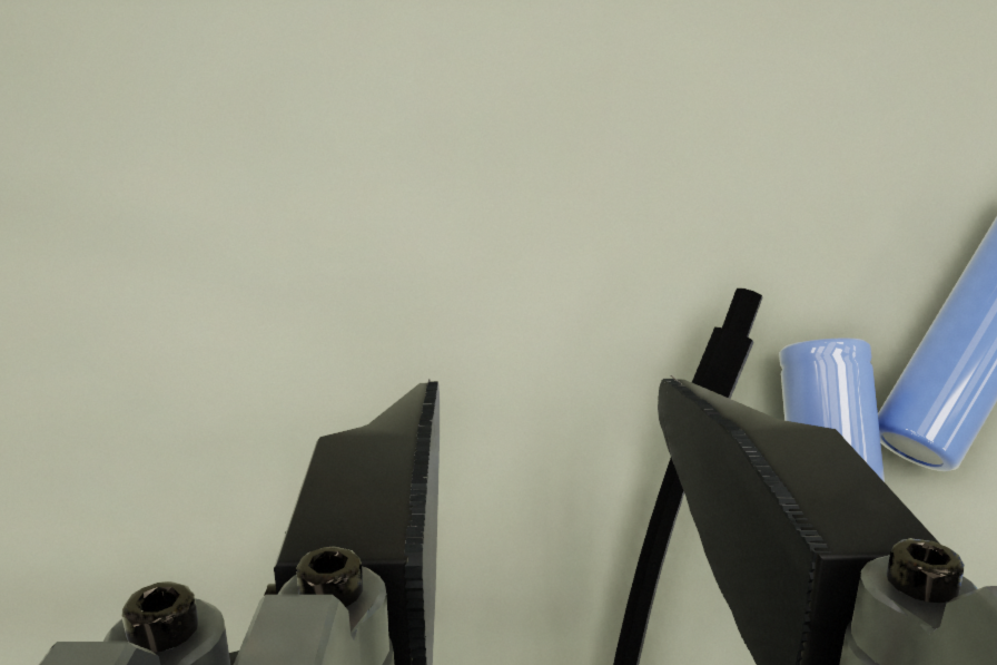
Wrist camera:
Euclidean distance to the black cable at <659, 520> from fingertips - 5 centimetres
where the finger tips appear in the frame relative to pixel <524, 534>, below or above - Above
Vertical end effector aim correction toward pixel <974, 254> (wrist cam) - Up
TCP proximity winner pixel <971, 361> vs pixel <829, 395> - Pixel <829, 395>
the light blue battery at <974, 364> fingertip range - 10 centimetres
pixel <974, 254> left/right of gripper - Right
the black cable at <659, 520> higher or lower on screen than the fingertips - Lower
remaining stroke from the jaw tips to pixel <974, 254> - 5 centimetres
